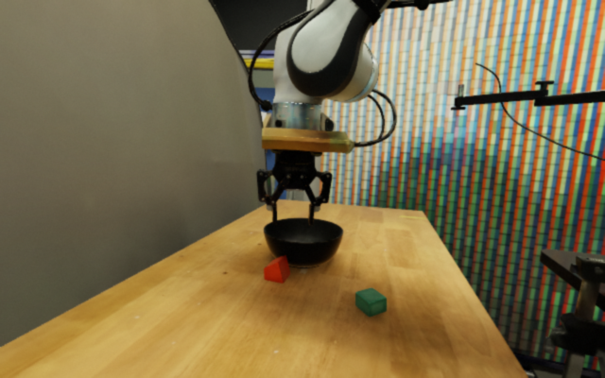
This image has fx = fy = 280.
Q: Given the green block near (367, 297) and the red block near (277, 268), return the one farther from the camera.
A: the red block
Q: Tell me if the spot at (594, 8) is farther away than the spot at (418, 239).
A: yep
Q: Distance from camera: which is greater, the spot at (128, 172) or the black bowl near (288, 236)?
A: the black bowl near (288, 236)
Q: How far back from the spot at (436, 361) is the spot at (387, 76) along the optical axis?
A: ~34.5 in
